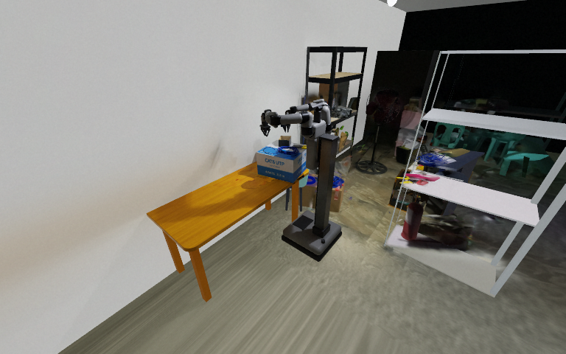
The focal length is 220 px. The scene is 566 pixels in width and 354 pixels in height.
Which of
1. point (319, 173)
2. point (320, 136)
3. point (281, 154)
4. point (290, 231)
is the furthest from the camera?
point (290, 231)

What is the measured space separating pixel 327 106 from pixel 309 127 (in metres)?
0.330

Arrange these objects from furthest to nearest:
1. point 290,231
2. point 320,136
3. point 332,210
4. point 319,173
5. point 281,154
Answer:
point 332,210
point 290,231
point 281,154
point 319,173
point 320,136

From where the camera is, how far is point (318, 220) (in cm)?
222.2

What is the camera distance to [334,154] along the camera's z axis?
1.878 m

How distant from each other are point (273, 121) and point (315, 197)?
1.516 metres

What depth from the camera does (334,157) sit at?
190.8 centimetres

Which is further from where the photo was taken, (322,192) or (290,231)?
(290,231)

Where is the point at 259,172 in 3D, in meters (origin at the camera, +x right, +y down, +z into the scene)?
(-0.247, -0.042, 2.308)

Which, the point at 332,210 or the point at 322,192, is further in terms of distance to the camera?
the point at 332,210

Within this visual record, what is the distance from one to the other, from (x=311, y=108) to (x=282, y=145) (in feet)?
2.145

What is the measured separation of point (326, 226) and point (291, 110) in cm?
119.7

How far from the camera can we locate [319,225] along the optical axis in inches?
88.07

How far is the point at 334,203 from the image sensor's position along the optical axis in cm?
286.1

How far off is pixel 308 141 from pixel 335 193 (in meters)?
1.123

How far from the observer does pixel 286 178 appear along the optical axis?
7.131 ft

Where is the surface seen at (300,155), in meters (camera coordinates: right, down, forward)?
(0.168, -0.204, 2.169)

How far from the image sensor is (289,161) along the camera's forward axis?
2.064 metres

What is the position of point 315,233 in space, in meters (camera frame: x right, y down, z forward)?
(0.327, 0.575, 2.283)

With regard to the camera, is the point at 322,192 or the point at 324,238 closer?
the point at 322,192

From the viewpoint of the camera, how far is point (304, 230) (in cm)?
234.9

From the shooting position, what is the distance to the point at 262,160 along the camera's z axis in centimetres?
221.1

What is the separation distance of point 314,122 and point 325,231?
108.0cm
